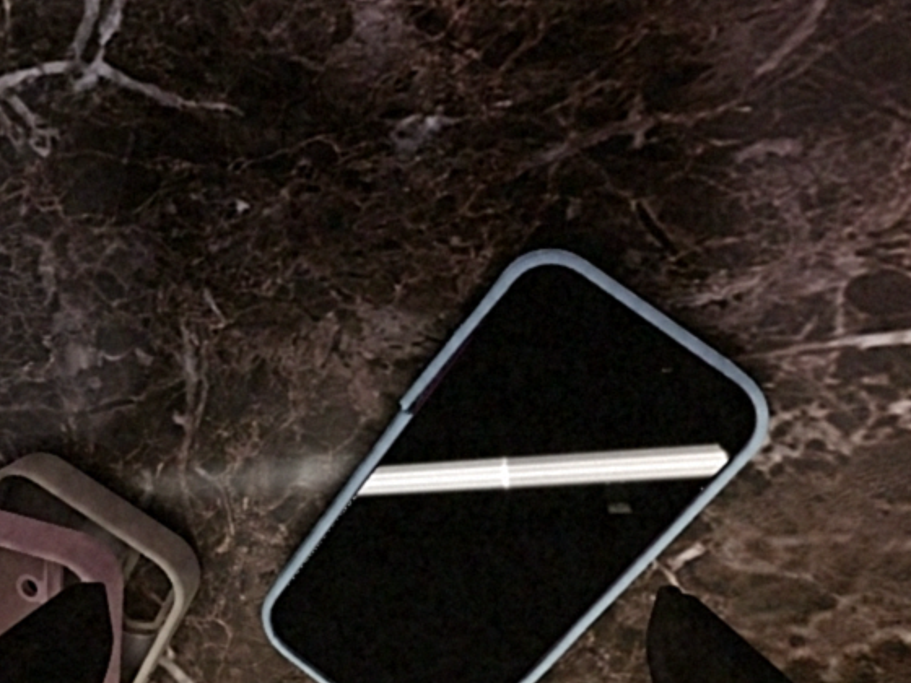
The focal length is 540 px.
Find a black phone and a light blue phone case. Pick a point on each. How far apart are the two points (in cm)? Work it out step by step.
Black phone: at (532, 452), depth: about 14.4 cm
Light blue phone case: at (742, 378), depth: about 13.1 cm
Gap across the image: about 5.3 cm
Depth gap = 14.4 - 13.1 = 1.3 cm
Straight-line distance = sqrt(gap across the image^2 + depth gap^2) = sqrt(5.3^2 + 1.3^2) = 5.5 cm
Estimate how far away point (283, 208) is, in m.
0.16
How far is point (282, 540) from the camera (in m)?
0.17
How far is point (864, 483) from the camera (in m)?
0.14
